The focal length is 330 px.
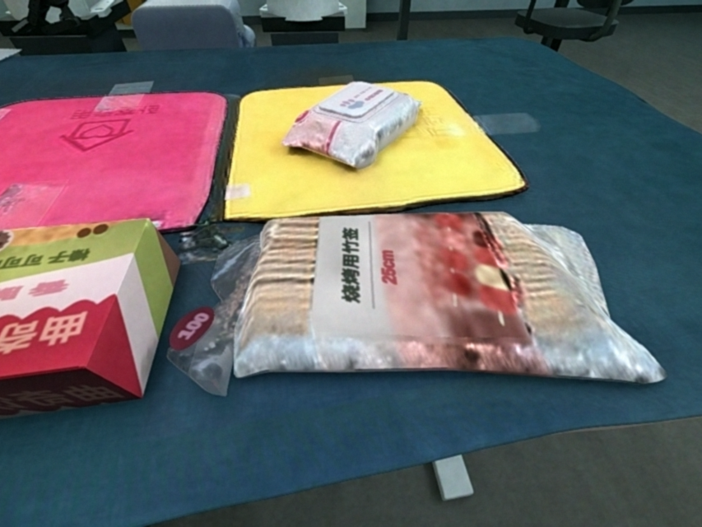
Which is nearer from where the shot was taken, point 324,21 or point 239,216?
point 239,216

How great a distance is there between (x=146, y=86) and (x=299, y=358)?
506 mm

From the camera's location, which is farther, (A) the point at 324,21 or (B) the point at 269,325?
(A) the point at 324,21

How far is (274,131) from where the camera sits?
1.251 feet

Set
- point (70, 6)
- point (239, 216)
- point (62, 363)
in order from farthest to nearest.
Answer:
point (70, 6), point (239, 216), point (62, 363)

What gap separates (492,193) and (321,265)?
185 millimetres

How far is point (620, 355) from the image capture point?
7.02 inches

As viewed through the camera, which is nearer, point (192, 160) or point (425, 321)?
point (425, 321)

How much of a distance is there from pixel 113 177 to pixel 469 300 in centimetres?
33.8

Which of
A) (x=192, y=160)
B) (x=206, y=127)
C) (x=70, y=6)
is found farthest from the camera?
(x=70, y=6)

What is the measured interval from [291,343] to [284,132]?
28.0 centimetres

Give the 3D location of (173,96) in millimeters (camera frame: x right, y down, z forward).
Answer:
(-239, -224, 448)

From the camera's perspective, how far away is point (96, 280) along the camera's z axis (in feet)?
0.58

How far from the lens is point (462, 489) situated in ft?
2.43

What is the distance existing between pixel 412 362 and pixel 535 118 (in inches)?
15.13

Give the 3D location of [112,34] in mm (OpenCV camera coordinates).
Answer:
(-533, -512, 746)

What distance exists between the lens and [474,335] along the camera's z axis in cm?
18.1

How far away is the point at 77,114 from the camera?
41.2cm

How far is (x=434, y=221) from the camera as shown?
23.9 centimetres

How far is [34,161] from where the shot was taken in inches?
13.30

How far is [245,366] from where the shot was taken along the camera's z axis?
18.3 cm

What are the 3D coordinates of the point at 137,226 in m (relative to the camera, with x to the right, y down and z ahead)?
(-0.132, -0.023, 0.205)

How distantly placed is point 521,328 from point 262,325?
144 millimetres
